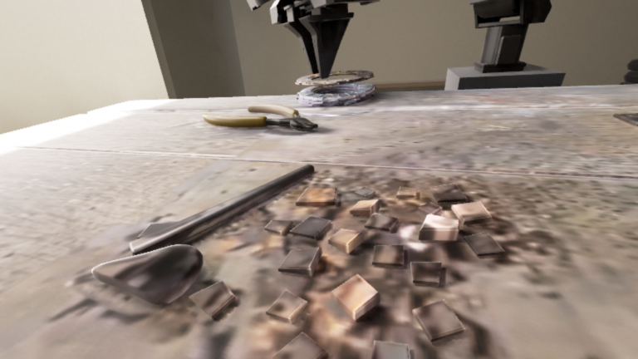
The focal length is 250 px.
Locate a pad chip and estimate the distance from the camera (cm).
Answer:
(293, 307), 7.2 cm

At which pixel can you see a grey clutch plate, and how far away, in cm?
[320, 83], 27.7 cm

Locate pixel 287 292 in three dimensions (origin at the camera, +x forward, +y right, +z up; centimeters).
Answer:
(7.6, -1.0, -3.5)

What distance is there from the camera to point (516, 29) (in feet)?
1.274

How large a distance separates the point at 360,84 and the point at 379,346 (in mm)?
319

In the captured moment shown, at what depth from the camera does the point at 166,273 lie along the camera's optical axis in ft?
0.259

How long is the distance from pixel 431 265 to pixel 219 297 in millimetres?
68

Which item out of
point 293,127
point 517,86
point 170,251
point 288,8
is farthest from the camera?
point 517,86

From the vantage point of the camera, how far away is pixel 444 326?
6.3cm

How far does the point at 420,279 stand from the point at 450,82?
1.678 feet

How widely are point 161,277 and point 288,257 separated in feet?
0.131

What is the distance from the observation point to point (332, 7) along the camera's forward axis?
271 millimetres

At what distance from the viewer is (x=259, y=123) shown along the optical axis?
0.777 ft

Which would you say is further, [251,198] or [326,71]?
[326,71]

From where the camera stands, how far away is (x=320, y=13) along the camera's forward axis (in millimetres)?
272

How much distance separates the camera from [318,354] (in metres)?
0.060

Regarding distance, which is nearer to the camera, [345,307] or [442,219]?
[345,307]

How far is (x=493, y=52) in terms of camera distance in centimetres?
41.6

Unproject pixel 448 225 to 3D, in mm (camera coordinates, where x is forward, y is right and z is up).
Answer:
(90, 47, -17)
